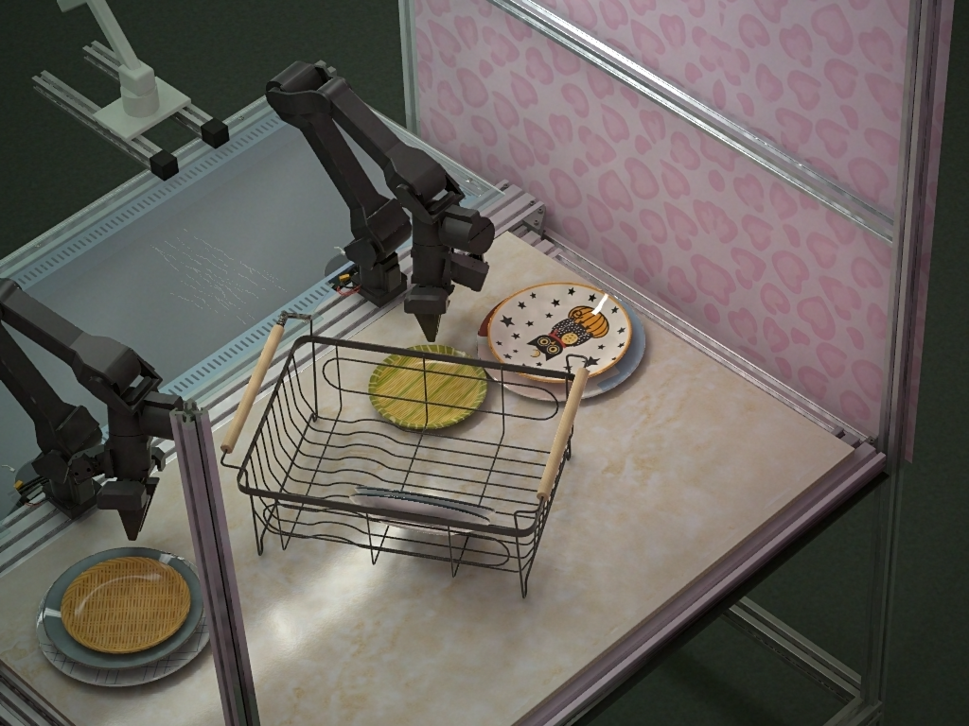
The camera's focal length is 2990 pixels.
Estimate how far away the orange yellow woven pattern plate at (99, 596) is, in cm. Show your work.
Actual span ≈ 17.8 cm
Opposite edges: (61, 605), (190, 605)
Span in pixels = 190 - 61 = 129 px
Distance from the camera = focal length · actual span / span in pixels = 2990 · 17.8 / 129 = 412.6 cm
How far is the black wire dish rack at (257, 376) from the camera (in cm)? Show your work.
Actual span ≈ 47.0 cm
Opposite edges: (231, 424), (560, 478)
Span in pixels = √((560 - 231)² + (478 - 424)²) = 333 px
Distance from the camera = focal length · actual span / span in pixels = 2990 · 47.0 / 333 = 422.0 cm
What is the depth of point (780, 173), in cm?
420.6
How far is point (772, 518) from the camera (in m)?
4.25
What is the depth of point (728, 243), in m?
4.46
